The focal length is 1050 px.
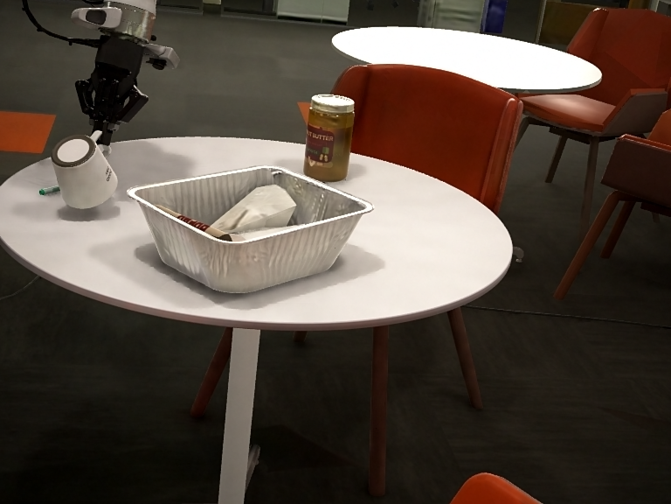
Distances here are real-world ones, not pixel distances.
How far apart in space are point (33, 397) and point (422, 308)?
1.416 metres

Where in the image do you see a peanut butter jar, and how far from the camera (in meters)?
(326, 162), 2.027 meters

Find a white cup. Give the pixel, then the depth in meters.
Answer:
(79, 173), 1.669 meters

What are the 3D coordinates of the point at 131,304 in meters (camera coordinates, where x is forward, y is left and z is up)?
(1.457, 0.284, -0.072)

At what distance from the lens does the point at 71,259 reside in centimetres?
157.3

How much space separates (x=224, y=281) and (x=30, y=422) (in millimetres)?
1218

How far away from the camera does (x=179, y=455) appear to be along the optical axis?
96.47 inches

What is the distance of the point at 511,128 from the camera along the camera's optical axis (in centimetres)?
256.1

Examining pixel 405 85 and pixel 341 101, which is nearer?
pixel 341 101

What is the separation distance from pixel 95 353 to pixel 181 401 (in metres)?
0.332

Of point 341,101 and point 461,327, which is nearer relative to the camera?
point 341,101

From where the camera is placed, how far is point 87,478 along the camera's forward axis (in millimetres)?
2327

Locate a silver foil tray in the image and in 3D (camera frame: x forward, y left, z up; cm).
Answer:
(255, 257), at (148.5, 11.3, -0.8)

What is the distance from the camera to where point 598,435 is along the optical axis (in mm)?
2757

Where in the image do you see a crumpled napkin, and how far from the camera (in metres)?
[247,214], 1.688 metres

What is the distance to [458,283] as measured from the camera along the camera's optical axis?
64.61 inches

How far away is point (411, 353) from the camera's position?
3.078 metres

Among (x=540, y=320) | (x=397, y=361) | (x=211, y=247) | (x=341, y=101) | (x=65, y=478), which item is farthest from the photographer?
(x=540, y=320)

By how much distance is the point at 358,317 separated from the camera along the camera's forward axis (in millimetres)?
1489

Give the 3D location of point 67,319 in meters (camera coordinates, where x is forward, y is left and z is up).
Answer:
(3.026, 0.773, -0.196)

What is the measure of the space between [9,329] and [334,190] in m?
1.568
